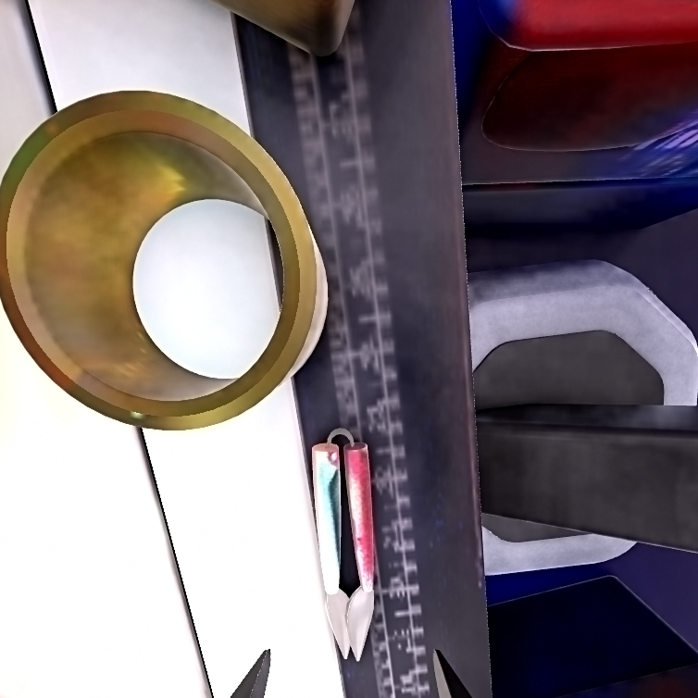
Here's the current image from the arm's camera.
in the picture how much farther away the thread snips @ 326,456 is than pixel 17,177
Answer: 1.5 inches
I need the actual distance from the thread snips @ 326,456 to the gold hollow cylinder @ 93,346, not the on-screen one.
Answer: 3.1 inches
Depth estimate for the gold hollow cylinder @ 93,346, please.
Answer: 4.3 inches
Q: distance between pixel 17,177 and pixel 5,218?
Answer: 0.4 inches
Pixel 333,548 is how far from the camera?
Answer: 5.4 inches
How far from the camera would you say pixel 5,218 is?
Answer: 3.8 inches
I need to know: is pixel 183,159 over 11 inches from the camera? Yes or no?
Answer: no
